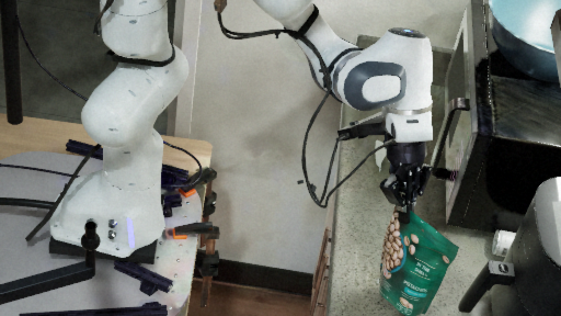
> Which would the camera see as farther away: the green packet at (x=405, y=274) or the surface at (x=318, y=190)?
surface at (x=318, y=190)
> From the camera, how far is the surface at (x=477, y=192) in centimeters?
214
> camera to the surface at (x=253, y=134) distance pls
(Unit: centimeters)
278
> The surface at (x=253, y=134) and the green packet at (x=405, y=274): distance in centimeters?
90
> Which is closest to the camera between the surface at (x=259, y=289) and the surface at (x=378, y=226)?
surface at (x=378, y=226)
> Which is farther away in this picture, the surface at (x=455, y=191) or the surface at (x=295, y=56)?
surface at (x=295, y=56)
